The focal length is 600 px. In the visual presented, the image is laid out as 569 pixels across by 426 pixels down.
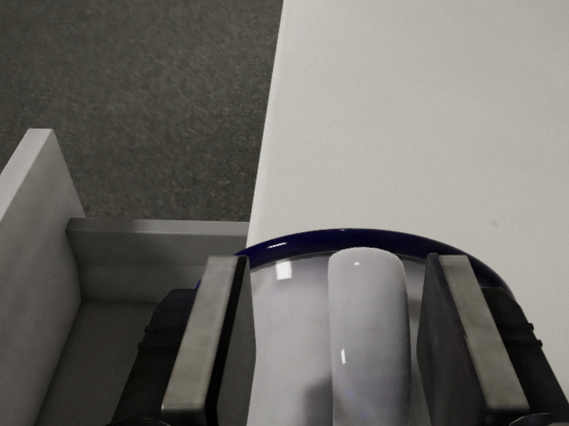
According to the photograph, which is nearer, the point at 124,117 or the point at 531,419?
the point at 531,419

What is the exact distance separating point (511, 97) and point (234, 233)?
0.217 m

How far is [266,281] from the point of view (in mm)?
140

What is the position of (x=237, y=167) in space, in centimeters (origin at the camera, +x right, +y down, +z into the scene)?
(-13.1, -12.7, 170.7)

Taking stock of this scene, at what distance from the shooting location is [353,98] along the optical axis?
1.120ft

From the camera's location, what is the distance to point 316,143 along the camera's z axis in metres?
0.312

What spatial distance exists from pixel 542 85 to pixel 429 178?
0.115m

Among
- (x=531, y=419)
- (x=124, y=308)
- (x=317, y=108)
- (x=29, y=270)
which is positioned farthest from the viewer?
(x=124, y=308)

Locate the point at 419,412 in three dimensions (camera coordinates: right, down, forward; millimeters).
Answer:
(26, 39, 114)

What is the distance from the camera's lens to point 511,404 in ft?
0.217

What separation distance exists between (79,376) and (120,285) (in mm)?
77

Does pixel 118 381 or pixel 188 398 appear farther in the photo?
pixel 118 381

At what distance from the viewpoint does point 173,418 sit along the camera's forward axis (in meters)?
0.069

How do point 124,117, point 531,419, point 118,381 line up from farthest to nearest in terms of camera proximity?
point 124,117
point 118,381
point 531,419

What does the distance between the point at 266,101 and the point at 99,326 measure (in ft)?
5.041

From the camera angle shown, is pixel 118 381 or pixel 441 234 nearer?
pixel 441 234

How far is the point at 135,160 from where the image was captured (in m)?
1.740

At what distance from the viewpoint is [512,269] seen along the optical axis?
9.70 inches

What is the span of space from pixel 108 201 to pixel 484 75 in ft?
4.565

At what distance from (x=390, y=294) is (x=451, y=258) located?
0.011m

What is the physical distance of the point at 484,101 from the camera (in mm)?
336

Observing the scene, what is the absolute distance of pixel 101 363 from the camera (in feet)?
1.472

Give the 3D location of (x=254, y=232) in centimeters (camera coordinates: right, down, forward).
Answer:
(-1.3, 0.9, 26.9)
